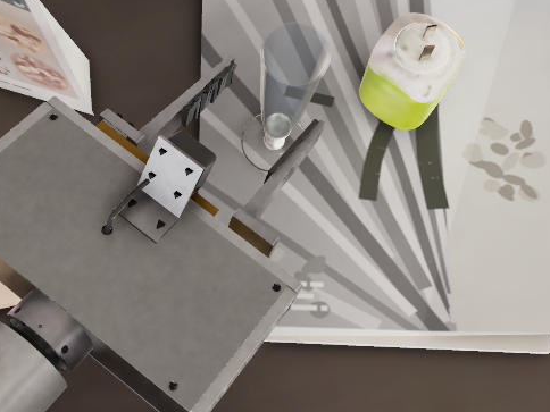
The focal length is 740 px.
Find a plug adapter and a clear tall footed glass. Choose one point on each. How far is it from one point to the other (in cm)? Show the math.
Plug adapter: pixel (403, 76), depth ≈ 47.0 cm
Clear tall footed glass: pixel (282, 103), depth ≈ 43.3 cm
Difference across the image ≈ 8.1 cm
Depth difference = 47.0 - 43.3 = 3.7 cm
Straight-line distance = sqrt(difference across the image^2 + depth difference^2) = sqrt(8.1^2 + 3.7^2) = 8.9 cm
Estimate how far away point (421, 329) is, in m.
0.50
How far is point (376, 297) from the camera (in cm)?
50.3
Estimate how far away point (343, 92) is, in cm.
54.5
